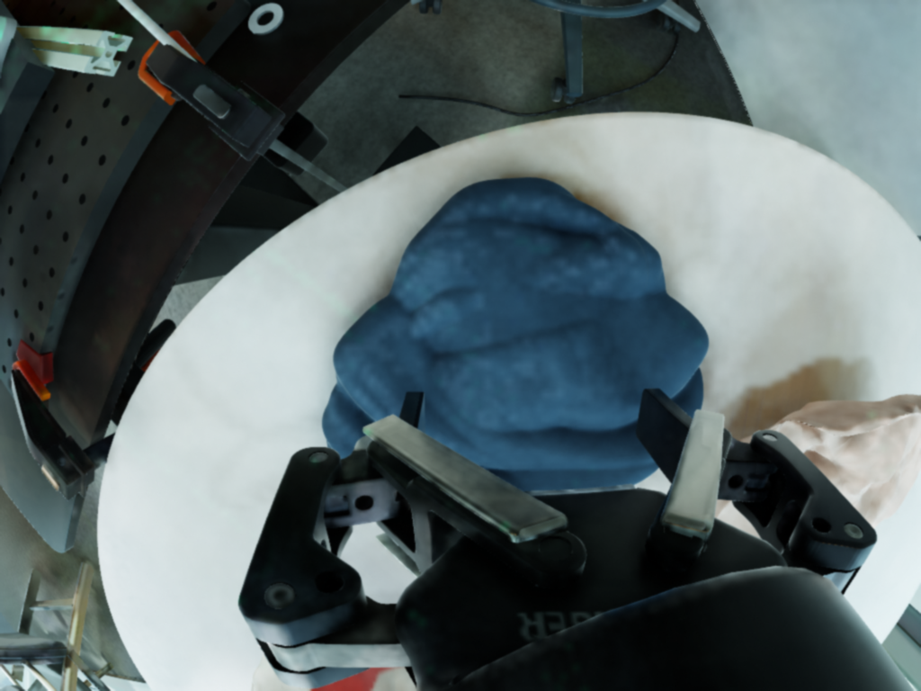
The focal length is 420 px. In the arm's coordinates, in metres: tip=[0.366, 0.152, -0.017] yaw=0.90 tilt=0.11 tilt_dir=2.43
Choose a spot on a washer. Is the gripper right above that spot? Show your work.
Washer: at (257, 29)
Going straight down, the gripper lands at: (522, 384)
Offset right in the picture ≈ -0.134 m
Offset up in the picture ≈ 0.185 m
Picture right, in the arm's axes = (cos(yaw), sin(yaw)) = (cos(0.90), sin(0.90)) = (0.622, 0.783)
Picture up, in the arm's axes = (-sin(yaw), cos(yaw)) = (-0.783, 0.622)
Move = offset right * picture right + offset up * picture up = -0.134 * (0.622, 0.783) + 0.185 * (-0.783, 0.622) = (-0.228, 0.010) m
New position = tip + move = (0.366, 0.152) + (-0.228, 0.010) = (0.138, 0.162) m
Distance to move = sqrt((-0.228)^2 + 0.010^2) = 0.228 m
Lined up (within 0.02 m)? 0.228 >= 0.02, so no
